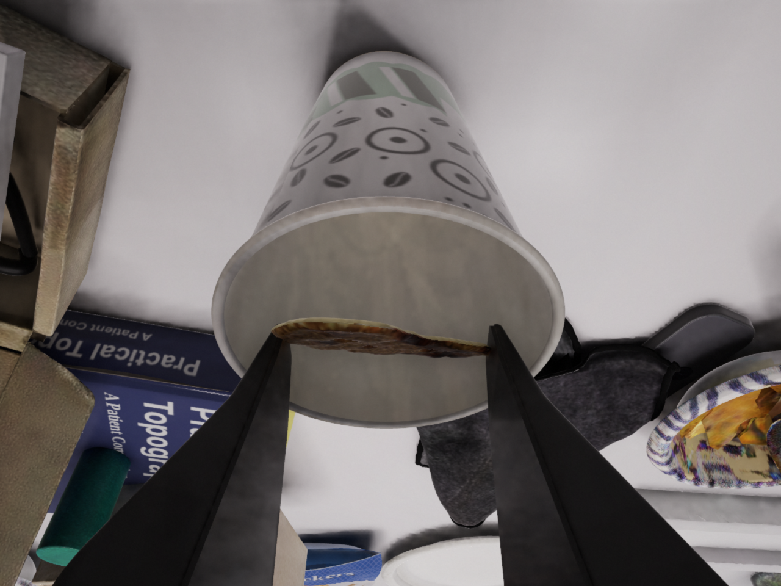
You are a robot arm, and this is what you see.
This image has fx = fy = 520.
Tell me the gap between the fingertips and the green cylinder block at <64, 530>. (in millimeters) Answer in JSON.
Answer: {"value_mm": 256}
